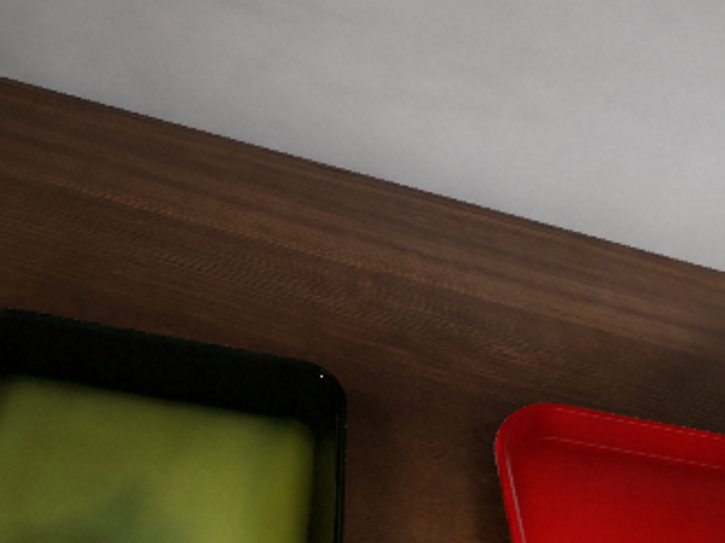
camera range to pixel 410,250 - 0.569 m
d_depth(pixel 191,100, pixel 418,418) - 0.214 m
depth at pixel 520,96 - 0.602 m
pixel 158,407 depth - 0.367 m
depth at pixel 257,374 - 0.369 m
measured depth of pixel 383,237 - 0.575 m
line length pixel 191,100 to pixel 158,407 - 0.347 m
